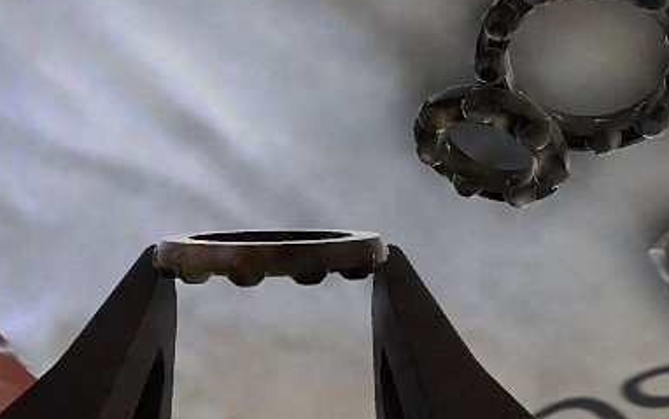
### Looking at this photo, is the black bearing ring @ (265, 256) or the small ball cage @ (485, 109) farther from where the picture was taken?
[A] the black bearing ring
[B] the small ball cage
[B]

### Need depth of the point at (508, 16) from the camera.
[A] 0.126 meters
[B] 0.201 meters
[A]

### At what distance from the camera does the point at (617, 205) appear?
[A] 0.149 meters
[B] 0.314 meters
[A]

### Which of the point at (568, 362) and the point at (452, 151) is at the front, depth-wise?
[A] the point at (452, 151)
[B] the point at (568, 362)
[A]

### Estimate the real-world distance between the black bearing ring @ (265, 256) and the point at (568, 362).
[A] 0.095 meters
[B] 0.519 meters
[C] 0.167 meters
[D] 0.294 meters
[A]

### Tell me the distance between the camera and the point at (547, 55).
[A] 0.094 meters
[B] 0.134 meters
[B]

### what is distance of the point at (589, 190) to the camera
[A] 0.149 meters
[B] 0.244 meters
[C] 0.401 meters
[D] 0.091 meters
[A]

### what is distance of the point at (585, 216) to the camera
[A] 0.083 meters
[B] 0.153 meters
[B]

